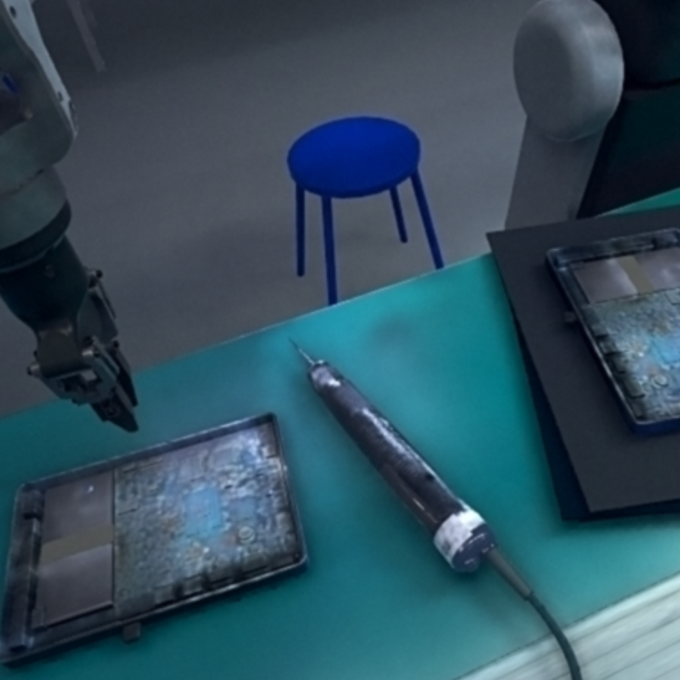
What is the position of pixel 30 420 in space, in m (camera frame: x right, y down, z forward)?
(-0.279, 0.072, 0.605)

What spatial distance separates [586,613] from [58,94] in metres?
0.44

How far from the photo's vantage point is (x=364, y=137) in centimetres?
141.8

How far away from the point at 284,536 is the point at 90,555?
0.477ft

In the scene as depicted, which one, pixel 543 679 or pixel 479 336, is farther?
pixel 479 336

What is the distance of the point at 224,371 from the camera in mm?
611

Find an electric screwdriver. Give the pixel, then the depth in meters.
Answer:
(467,536), 0.432 meters

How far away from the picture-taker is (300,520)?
0.50 m

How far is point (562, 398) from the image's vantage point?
518 mm

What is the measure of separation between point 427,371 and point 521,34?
0.37m

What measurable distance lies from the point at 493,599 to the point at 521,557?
0.04 m

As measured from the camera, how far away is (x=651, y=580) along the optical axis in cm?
43.1

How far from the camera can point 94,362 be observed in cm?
40.8

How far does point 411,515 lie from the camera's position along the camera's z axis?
0.49 metres

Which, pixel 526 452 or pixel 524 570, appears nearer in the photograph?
pixel 524 570

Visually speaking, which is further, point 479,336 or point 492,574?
point 479,336

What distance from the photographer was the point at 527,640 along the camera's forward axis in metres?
0.42

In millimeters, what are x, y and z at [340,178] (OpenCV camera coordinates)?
(4, -338, 1322)

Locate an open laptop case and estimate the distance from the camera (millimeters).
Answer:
(75,579), 485 millimeters
